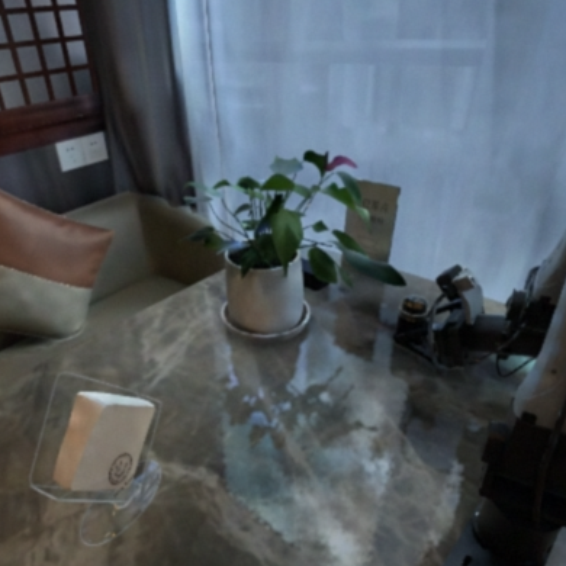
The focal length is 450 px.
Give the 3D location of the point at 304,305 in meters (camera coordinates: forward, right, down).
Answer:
(0.845, 0.034, 0.042)

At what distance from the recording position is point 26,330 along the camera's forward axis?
1168mm

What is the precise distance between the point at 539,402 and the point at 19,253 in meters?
1.173

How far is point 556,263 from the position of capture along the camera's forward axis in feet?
1.774

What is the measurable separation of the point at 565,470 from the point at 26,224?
1.232m

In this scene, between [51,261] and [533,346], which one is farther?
[51,261]

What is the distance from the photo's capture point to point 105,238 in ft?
4.442

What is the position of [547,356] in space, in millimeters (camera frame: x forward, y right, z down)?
(419, 221, 64)

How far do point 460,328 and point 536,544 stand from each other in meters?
0.305

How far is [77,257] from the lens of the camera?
125.8 cm

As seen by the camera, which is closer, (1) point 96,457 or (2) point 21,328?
(1) point 96,457

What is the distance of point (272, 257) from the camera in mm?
771

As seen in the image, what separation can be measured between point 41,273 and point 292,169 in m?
0.797

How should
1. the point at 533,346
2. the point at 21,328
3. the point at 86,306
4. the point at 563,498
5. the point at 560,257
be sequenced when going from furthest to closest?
1. the point at 86,306
2. the point at 21,328
3. the point at 533,346
4. the point at 560,257
5. the point at 563,498

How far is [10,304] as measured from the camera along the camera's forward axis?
1.118m

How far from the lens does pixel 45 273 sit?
117.3 cm

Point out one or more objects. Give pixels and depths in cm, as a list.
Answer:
- clear napkin holder (113, 495): 45.9 cm
- potted plant (267, 280): 73.3 cm
- plant pot saucer (234, 327): 80.4 cm

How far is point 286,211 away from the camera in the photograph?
0.670 m
